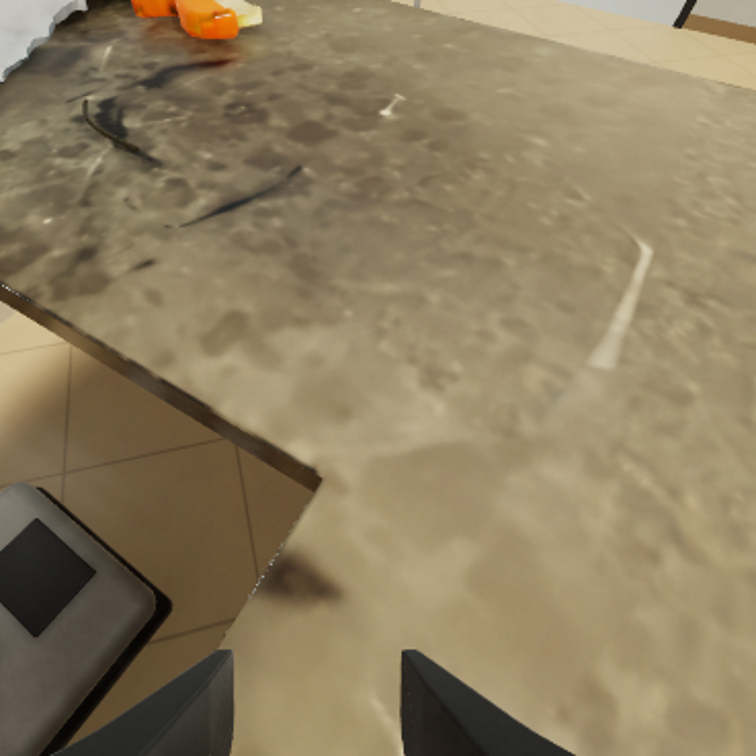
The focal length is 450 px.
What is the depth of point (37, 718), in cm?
82.0
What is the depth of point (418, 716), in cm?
6.1
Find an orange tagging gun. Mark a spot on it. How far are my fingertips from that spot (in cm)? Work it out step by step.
Where the fingertips would meet: pixel (317, 686), depth ≈ 7.6 cm
Orange tagging gun: pixel (216, 9), depth ≈ 42.9 cm
Forward = object depth - fingertip depth = 42.9 - 7.6 = 35.3 cm
Right of the fingertips ≈ -9.9 cm
Down from the fingertips ≈ -40.5 cm
Distance = √(forward² + right² + down²) = √(35.3² + (-9.9)² + (-40.5)²) = 54.6 cm
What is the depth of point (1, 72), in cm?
39.2
